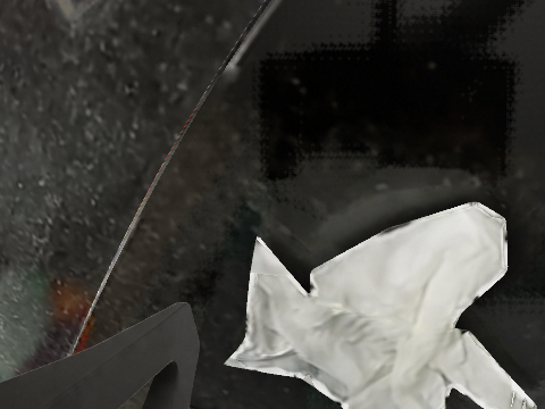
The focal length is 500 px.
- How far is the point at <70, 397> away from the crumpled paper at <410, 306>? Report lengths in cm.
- 10 centimeters.
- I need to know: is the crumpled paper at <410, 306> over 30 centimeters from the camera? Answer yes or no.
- No.
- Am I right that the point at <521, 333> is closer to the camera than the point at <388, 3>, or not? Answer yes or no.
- No.
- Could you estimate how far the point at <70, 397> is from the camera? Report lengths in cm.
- 7 centimeters.
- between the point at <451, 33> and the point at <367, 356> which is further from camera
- The point at <367, 356>.
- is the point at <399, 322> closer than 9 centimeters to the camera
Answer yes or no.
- No.
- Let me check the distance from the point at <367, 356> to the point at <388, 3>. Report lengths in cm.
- 11 centimeters.
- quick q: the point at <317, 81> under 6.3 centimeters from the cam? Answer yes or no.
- No.
